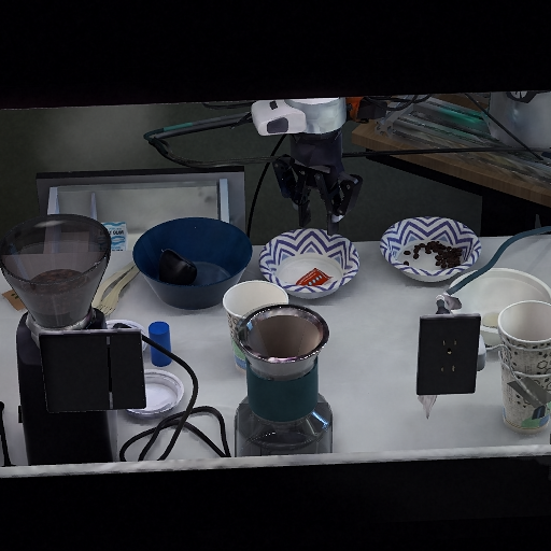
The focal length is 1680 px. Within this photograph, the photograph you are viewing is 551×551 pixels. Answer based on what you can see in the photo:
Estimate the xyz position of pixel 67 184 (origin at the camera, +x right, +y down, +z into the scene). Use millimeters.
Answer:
(-353, -154, 2851)

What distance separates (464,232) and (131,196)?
0.61 metres

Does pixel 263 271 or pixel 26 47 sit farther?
pixel 263 271

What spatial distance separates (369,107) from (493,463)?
582 mm

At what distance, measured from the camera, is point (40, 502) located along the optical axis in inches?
80.91

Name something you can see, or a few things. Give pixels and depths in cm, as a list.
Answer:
- glass coffee maker [299,409]: 204.7 cm
- electrical outlet [468,344]: 194.1 cm
- patterned paper bowl [282,270]: 253.1 cm

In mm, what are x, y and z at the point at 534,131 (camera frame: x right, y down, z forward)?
(444, -247, 2883)

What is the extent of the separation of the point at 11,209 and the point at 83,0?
2.59 metres

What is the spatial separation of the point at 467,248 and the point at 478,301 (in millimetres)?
123

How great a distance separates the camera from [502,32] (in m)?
1.71

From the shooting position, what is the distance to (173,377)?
7.578ft

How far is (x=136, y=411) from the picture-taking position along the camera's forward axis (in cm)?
227.4

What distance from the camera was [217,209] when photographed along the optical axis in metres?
2.90

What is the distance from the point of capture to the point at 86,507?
2064 mm

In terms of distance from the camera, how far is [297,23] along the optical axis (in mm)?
1688

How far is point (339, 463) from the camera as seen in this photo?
6.702ft

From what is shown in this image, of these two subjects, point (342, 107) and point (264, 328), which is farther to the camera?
point (342, 107)
